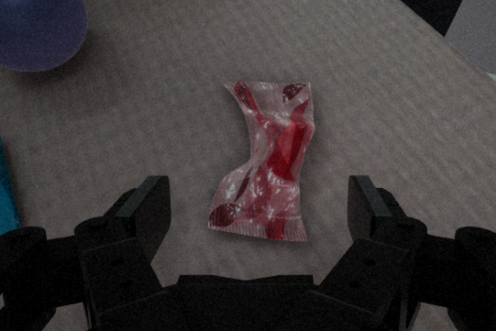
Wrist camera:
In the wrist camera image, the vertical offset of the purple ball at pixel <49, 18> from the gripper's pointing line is 0.069 metres up.
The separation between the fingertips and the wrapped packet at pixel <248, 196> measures 0.038 metres.
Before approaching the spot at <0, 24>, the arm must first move 0.132 metres to the left and 0.066 metres up.
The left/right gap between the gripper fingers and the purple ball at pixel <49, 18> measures 0.113 metres to the left.
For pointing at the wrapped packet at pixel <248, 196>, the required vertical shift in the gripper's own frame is down.
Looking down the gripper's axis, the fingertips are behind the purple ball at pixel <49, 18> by 0.071 metres.
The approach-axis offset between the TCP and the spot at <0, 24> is 0.061 metres.
